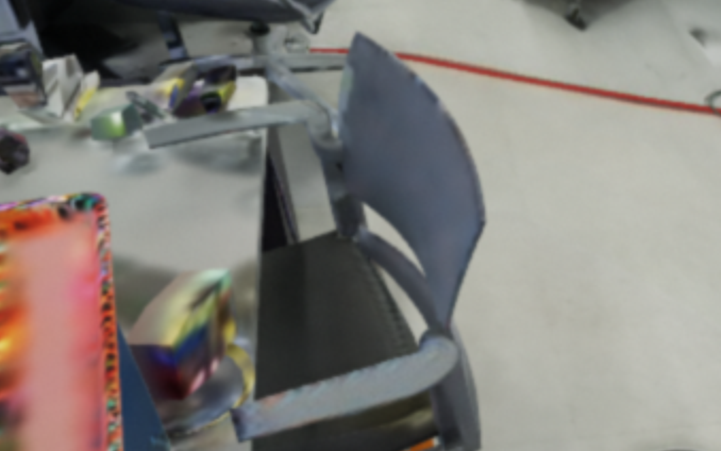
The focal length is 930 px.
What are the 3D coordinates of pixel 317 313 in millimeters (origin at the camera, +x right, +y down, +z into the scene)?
(-62, 137, 1465)

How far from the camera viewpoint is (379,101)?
134.6 centimetres

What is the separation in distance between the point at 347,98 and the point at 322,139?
8.4 centimetres

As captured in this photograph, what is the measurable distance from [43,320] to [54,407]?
10.9cm

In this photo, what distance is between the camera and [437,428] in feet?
4.039

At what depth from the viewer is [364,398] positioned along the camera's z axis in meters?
1.026

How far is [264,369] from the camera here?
1.392 m

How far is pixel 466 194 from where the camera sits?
1.097 m

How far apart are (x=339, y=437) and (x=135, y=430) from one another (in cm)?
34.2

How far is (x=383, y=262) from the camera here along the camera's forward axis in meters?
1.552

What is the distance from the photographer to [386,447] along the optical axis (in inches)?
48.40

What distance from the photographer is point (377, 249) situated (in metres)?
1.555

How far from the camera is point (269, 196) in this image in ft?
6.531

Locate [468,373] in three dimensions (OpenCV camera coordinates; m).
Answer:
(0.155, 0.213, 1.328)

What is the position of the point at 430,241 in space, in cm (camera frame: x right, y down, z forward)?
(9.3, 2.1, 123.1)
